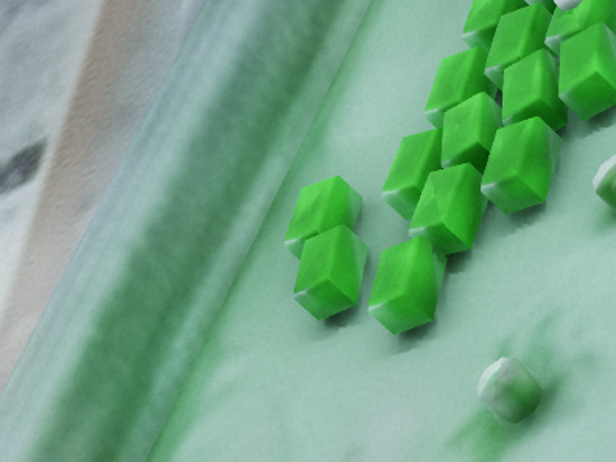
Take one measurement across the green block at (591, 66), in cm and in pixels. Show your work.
Real span ≈ 1.6 cm
Edge pixels: (590, 118), (593, 25)
Span in pixels = √((593 − 590)² + (118 − 25)²) = 93 px
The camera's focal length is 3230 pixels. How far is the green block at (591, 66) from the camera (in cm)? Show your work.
Depth = focal length × real span ÷ span in pixels = 3230 × 1.6 ÷ 93 = 55.6 cm
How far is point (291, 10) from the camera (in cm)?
63.8
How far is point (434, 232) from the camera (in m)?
0.562
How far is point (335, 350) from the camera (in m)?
0.574
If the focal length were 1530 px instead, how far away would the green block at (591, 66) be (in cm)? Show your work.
Depth = focal length × real span ÷ span in pixels = 1530 × 1.6 ÷ 93 = 26.3 cm
